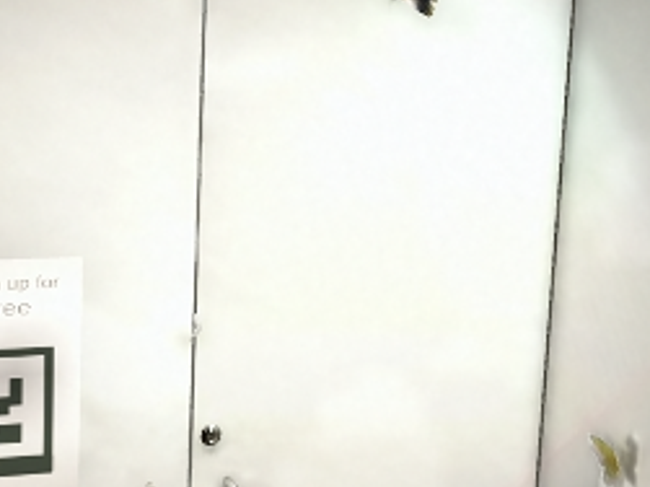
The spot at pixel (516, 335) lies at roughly 5.4 feet from the camera.
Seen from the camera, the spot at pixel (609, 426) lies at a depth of 5.2 feet.
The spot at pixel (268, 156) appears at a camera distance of 5.0 feet.
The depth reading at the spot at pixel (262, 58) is 4.9 feet.
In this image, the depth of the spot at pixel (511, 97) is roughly 5.2 feet.
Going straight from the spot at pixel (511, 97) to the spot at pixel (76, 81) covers 1.5 feet.
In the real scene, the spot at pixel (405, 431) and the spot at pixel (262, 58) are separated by 1.4 feet, point to point.
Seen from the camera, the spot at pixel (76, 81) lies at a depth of 4.7 feet.
